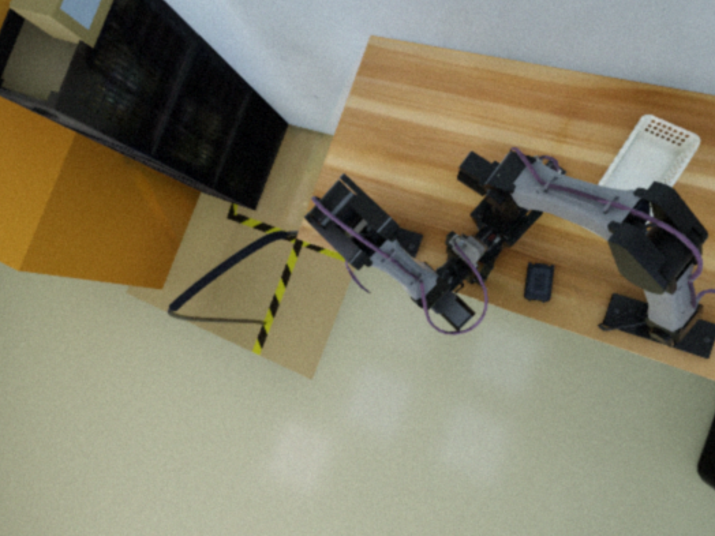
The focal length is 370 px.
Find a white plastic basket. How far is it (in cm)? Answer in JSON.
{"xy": [636, 164], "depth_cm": 84.1}
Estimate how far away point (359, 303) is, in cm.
173.1
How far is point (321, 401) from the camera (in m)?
1.72
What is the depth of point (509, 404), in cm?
154.2
